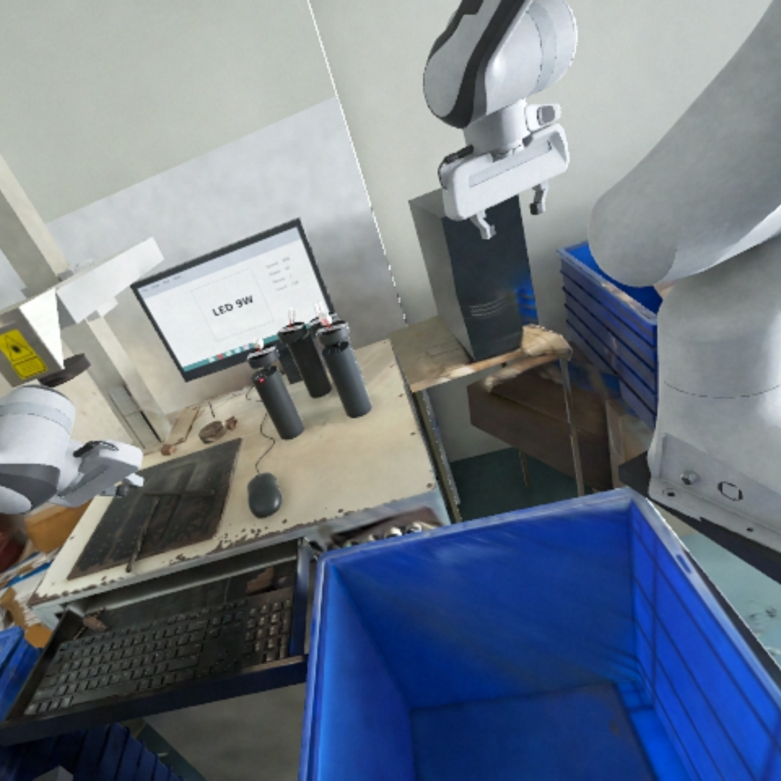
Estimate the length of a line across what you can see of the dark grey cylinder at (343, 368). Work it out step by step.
Real span ≈ 23.7 cm
Endpoints: (326, 312), (358, 417)
Apparent span = √((358 - 326)² + (417 - 312)²) = 110 px
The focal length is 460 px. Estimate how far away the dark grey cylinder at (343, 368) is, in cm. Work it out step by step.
Distance from the camera = focal length · real span / apparent span = 460 · 23.7 / 110 = 99.1 cm
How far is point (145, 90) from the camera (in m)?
1.170
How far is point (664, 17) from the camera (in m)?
1.241
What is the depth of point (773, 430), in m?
0.463
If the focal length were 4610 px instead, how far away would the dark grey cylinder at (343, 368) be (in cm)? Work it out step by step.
Distance from the camera = focal length · real span / apparent span = 4610 · 23.7 / 110 = 993.2 cm
